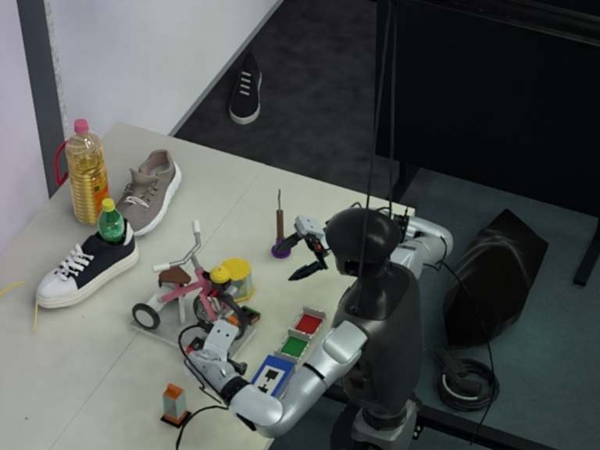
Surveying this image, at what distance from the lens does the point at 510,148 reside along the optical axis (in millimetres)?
4687

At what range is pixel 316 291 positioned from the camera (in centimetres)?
352.1

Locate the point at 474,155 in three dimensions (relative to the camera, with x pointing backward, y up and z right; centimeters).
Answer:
(-476.8, 21.1, 53.4)

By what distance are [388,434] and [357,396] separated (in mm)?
146

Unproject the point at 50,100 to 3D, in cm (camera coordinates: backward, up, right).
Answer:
(-363.5, 29.0, -58.1)

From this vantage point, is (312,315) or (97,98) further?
(97,98)

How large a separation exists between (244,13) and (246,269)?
1.288 meters

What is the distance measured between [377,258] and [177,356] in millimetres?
642

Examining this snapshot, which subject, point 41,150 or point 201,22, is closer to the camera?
point 41,150

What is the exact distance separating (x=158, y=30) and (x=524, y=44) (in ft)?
3.513

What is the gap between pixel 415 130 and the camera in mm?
4808

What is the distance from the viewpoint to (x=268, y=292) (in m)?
3.521

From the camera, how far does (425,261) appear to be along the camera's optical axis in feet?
10.619

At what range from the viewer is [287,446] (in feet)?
13.918

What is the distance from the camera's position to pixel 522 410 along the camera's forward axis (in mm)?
4324

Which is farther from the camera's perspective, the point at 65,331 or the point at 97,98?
the point at 97,98

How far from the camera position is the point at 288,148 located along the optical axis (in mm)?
5157
